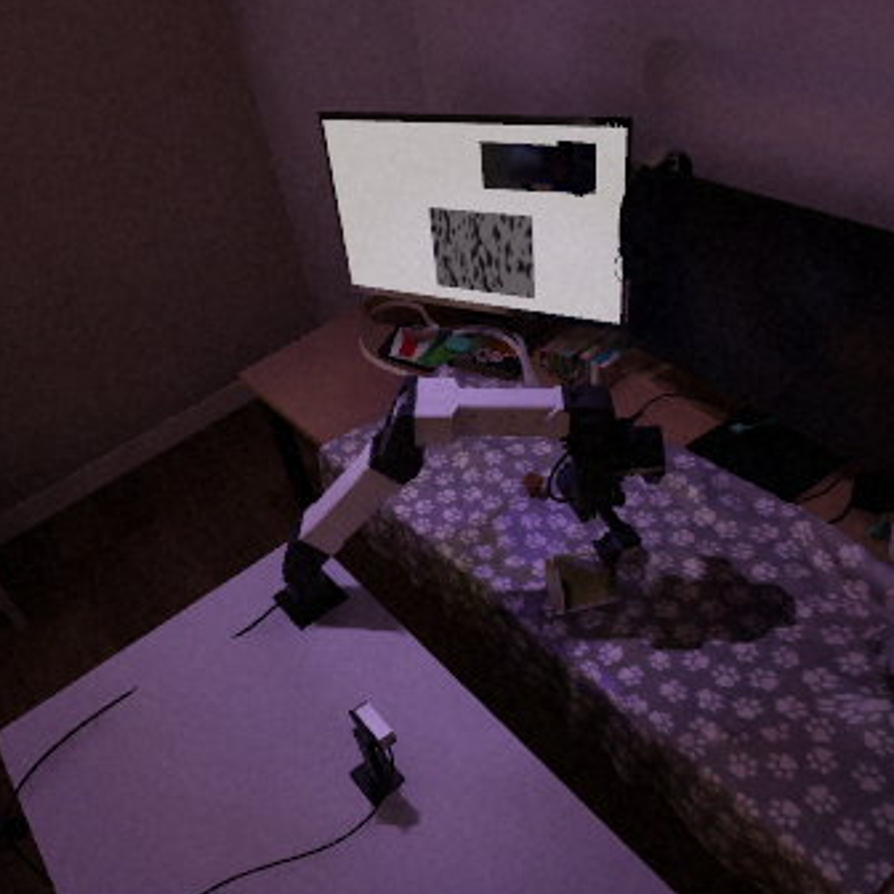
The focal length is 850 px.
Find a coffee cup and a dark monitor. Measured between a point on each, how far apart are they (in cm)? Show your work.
Coffee cup: at (589, 586), depth ≈ 124.4 cm
Dark monitor: at (818, 304), depth ≈ 120.0 cm
Offset in the image plane ≈ 50.8 cm
Depth offset = 124.4 − 120.0 = 4.4 cm
Total distance = √(offset in the image plane² + depth offset²) = √(50.8² + 4.4²) = 51.0 cm
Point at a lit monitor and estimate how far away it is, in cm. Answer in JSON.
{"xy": [488, 246], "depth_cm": 163.1}
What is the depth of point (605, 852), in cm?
102.3
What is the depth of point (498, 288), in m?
1.68
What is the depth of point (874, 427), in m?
1.21
